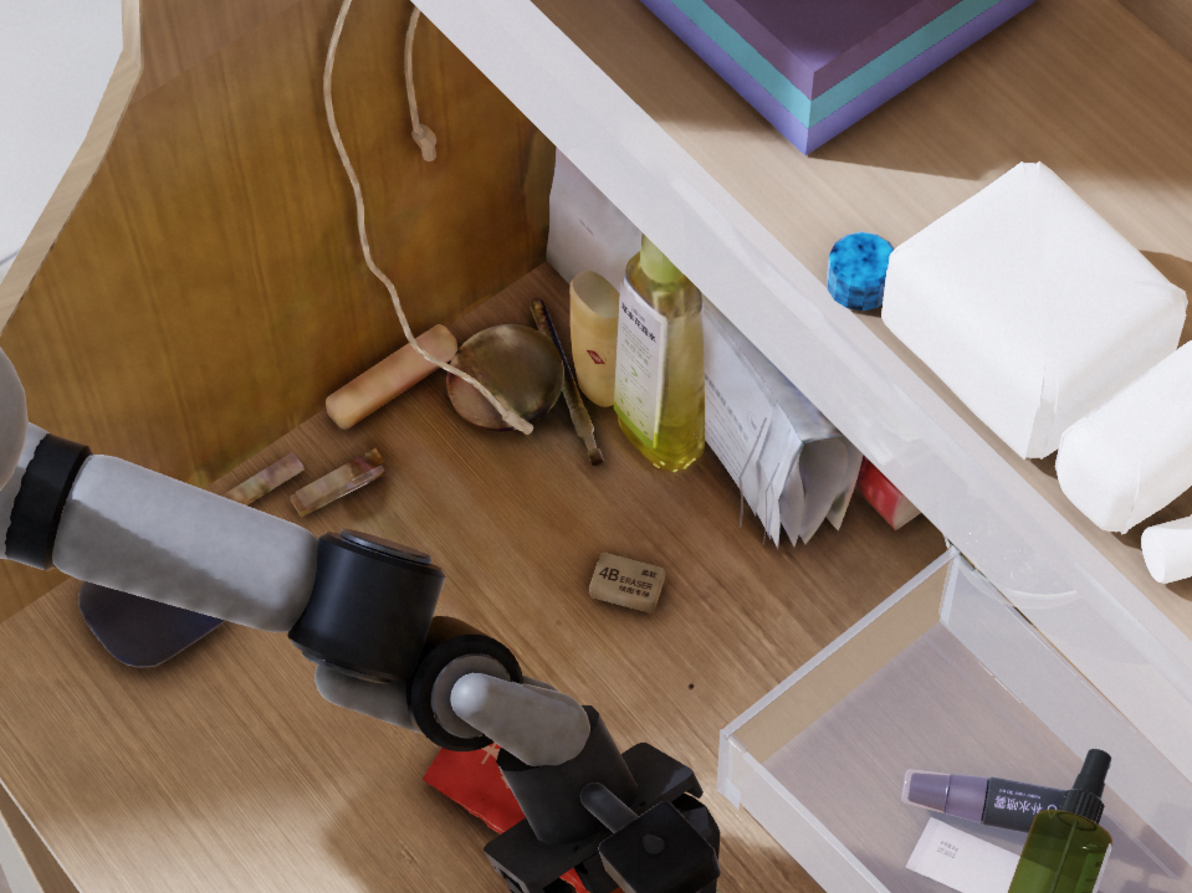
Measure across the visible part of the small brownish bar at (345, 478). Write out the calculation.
Physical span ≈ 6.0 cm
Endpoints: (293, 506), (382, 459)
Apparent span = sqrt((382 - 293)^2 + (506 - 459)^2) = 101 px
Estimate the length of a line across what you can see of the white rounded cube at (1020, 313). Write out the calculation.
Physical span ≈ 9.4 cm
Endpoints: (948, 386), (1110, 224)
Apparent span = sqrt((1110 - 948)^2 + (386 - 224)^2) = 229 px
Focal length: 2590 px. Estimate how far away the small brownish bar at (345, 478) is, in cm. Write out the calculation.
Depth = focal length * physical span / apparent span = 2590 * 6.0 / 101 = 153.9 cm
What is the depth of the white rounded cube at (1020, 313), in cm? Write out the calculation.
Depth = focal length * physical span / apparent span = 2590 * 9.4 / 229 = 106.3 cm
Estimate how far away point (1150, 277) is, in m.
1.07
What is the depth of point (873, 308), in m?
1.14
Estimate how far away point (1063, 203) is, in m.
1.09
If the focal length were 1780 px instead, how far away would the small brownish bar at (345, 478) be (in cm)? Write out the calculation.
Depth = focal length * physical span / apparent span = 1780 * 6.0 / 101 = 105.7 cm
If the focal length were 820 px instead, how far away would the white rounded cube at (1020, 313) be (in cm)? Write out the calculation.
Depth = focal length * physical span / apparent span = 820 * 9.4 / 229 = 33.7 cm
